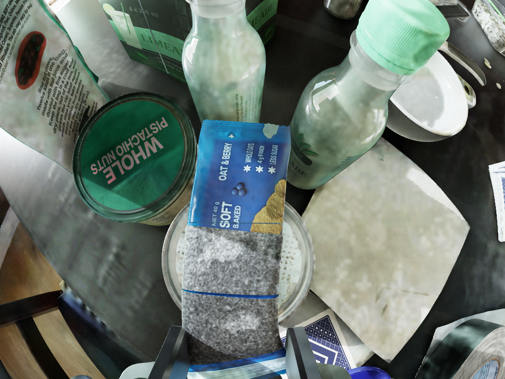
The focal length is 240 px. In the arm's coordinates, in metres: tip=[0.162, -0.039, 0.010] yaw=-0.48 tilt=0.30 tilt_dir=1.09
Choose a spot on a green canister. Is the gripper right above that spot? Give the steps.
Green canister: pixel (157, 161)
Spot straight below the gripper: (239, 322)
Gap right in the image ≈ -0.048 m
Gap up in the image ≈ 0.094 m
Image right, in the arm's axes = (cos(yaw), sin(yaw)) = (cos(-0.48), sin(-0.48)) = (0.887, -0.462)
Image up, in the arm's axes = (-sin(yaw), cos(yaw)) = (0.462, 0.887)
Move = gap right · image right + gap up · image up = -0.048 · (0.887, -0.462) + 0.094 · (0.462, 0.887) = (0.001, 0.106) m
New position = tip + move = (0.162, -0.039) + (0.001, 0.106) = (0.163, 0.067) m
Length of the move = √(0.001² + 0.106²) = 0.106 m
Lined up (within 0.02 m)? 0.106 ≥ 0.02, so no
